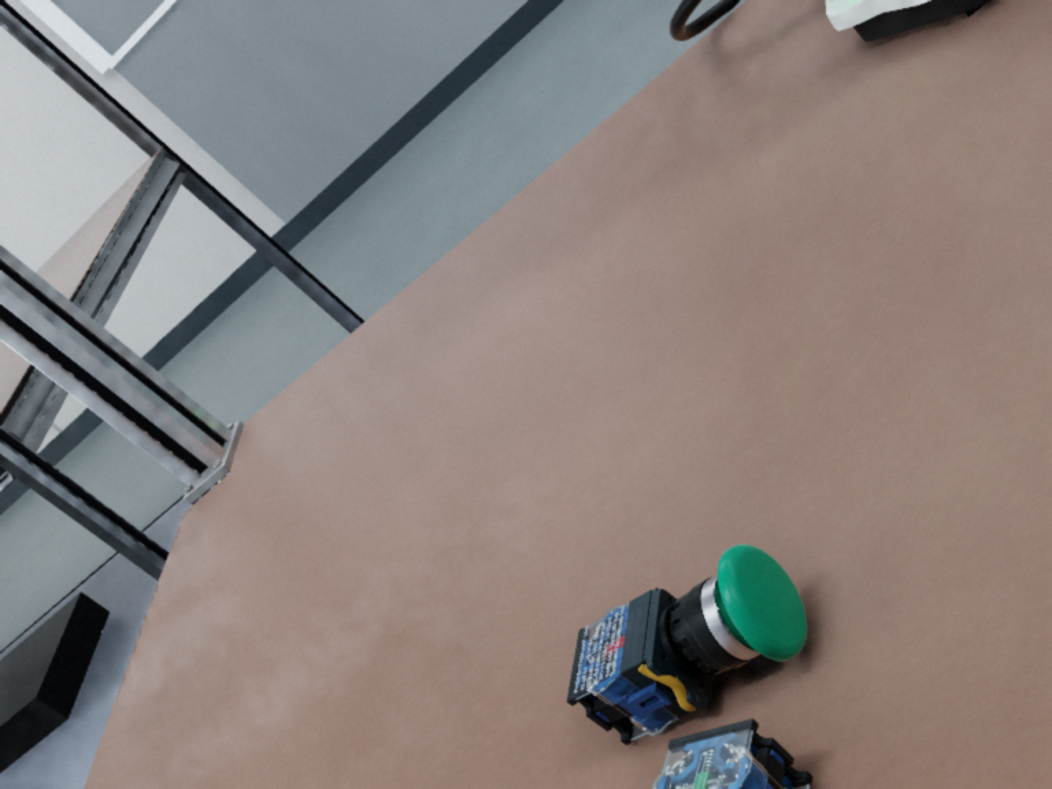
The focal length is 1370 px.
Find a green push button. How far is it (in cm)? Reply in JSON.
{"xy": [726, 617], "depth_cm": 43.8}
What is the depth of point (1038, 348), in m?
0.461
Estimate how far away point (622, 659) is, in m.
0.457
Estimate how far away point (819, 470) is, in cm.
50.4
